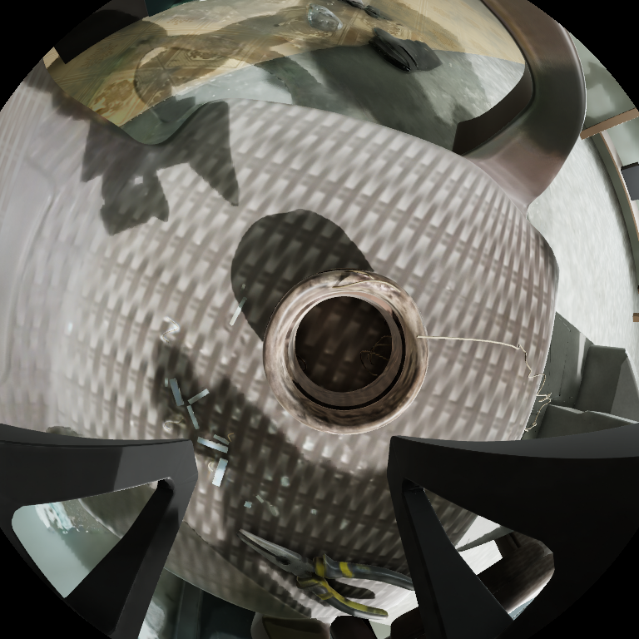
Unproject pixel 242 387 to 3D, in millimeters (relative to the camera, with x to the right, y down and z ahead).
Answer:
(-63, 56, 204)

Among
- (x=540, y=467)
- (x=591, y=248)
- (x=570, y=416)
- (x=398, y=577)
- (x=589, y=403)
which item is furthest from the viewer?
(x=591, y=248)

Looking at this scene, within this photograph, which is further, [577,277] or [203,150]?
[577,277]

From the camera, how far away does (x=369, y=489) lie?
19.3 centimetres

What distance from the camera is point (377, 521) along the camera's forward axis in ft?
0.607

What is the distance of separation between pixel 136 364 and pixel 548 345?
0.392 m

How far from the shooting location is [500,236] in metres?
0.180

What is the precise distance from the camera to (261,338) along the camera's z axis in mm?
205

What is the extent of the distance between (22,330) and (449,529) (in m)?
0.424

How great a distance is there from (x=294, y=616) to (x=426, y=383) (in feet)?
0.935

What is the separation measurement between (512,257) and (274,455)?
0.880ft

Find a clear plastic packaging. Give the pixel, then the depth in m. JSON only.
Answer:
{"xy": [319, 23], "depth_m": 0.458}

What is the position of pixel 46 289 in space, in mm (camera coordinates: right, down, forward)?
(-231, -25, 134)

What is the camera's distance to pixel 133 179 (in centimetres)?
16.8

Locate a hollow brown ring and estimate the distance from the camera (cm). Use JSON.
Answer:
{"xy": [300, 390], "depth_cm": 16.0}

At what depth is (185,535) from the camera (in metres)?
0.168

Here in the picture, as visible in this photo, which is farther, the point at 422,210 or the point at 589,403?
the point at 589,403

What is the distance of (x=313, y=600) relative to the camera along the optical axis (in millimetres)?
157

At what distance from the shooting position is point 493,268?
7.28 inches
